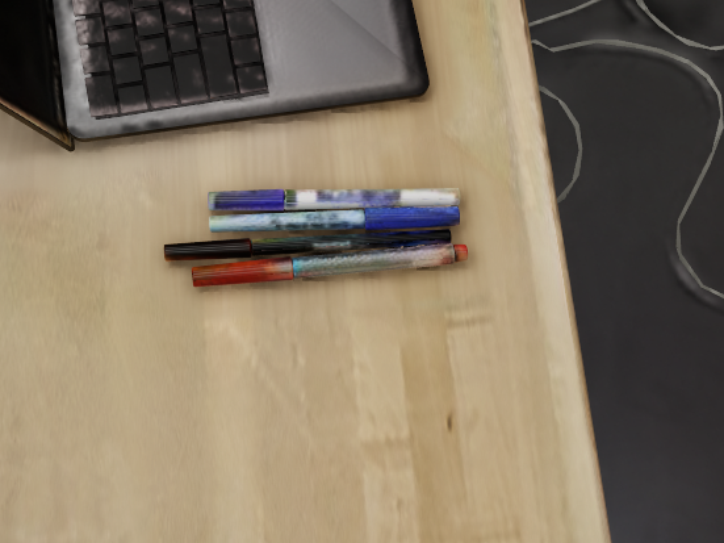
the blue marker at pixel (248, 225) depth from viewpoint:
0.85 metres
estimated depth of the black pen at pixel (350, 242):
0.84 metres
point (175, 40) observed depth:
0.89 metres
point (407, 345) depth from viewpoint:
0.83 metres
